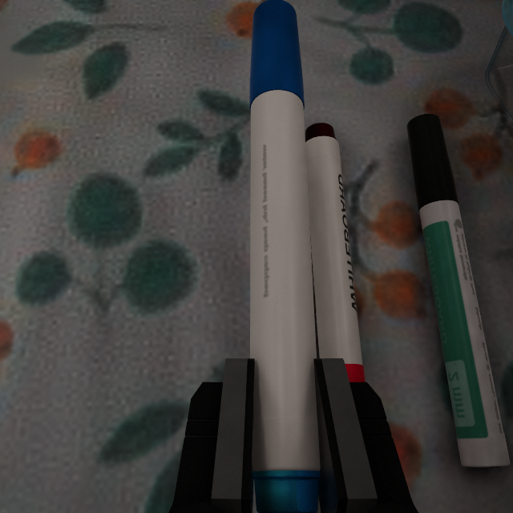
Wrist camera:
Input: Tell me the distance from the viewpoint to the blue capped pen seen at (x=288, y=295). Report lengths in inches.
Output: About 5 in.
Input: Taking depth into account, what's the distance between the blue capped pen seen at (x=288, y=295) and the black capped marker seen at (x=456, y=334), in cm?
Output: Around 10 cm.
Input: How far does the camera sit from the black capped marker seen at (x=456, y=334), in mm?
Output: It's 187 mm away.
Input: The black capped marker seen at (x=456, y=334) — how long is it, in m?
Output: 0.10 m end to end.
